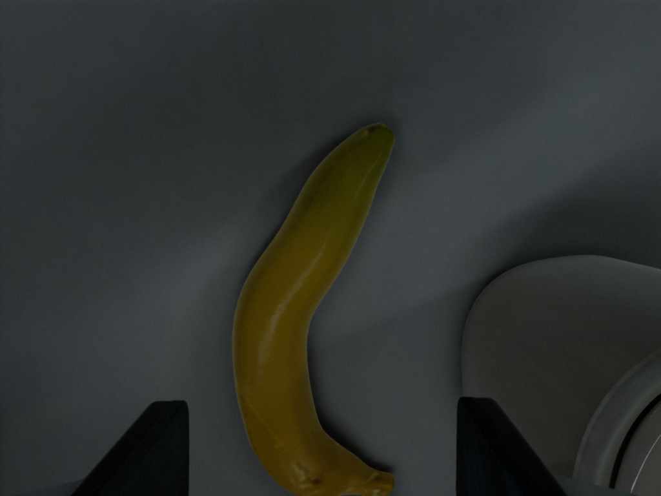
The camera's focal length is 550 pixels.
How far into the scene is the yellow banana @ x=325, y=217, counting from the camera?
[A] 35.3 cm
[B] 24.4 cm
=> [B]
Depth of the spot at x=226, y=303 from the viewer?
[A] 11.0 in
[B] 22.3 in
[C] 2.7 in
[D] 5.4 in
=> [A]
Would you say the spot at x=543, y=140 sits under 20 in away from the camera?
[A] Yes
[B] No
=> [A]
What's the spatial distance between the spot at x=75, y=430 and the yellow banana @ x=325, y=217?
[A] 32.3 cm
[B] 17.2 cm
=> [B]
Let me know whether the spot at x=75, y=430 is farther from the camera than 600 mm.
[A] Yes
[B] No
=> [B]
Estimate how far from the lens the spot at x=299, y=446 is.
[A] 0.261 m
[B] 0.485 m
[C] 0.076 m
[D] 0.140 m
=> [A]
